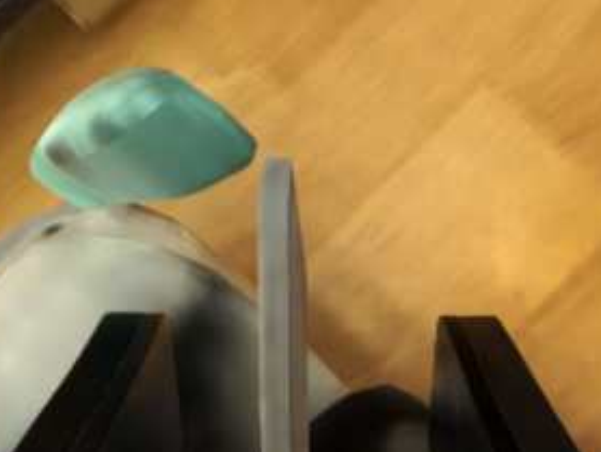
**Question:** distance camera the spot at pixel (271, 52)
(Unit: cm) Tell me briefly.
**Answer:** Roughly 25.0 cm.

**Question:** Okay, the spot at pixel (163, 299) versus the spot at pixel (450, 407): which one's closer to the camera? Answer in a sentence.
**Answer:** It's the spot at pixel (450, 407).

**Question:** What is the range offset of the spot at pixel (524, 78) behind the spot at pixel (135, 258), in cm? Tell me briefly.
**Answer:** Around 15.0 cm deeper.

**Question:** How far away does the spot at pixel (535, 5) sit from the point where this was shot, in cm? Answer in a sentence.
**Answer:** I'd estimate 24.9 cm.

**Question:** How far does the spot at pixel (20, 375) lie from the point of view of this shot, in cm? Tell me briefly.
**Answer:** Estimated at 8.8 cm.

**Question:** Distance between the spot at pixel (163, 299) and the spot at pixel (135, 258) please
(Unit: cm) Answer in a sentence.
**Answer:** My estimate is 0.8 cm.

**Question:** dist the spot at pixel (271, 52) to the spot at pixel (450, 407), in cm? Tell me briefly.
**Answer:** Straight line: 21.0 cm.

